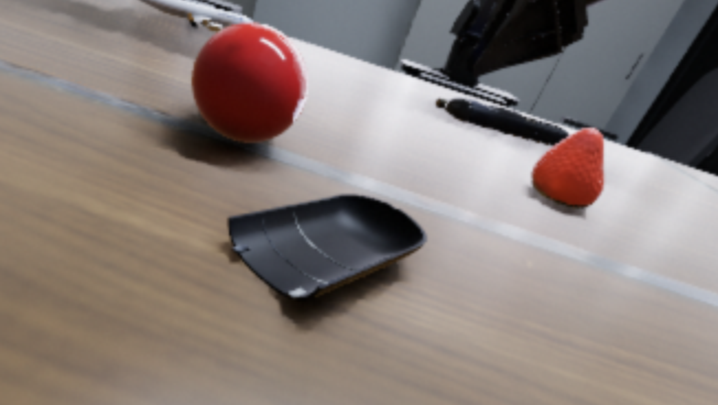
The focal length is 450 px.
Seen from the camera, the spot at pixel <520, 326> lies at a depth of 17 cm.
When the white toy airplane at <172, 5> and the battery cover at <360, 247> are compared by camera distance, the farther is the white toy airplane.
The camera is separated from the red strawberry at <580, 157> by 30 cm.
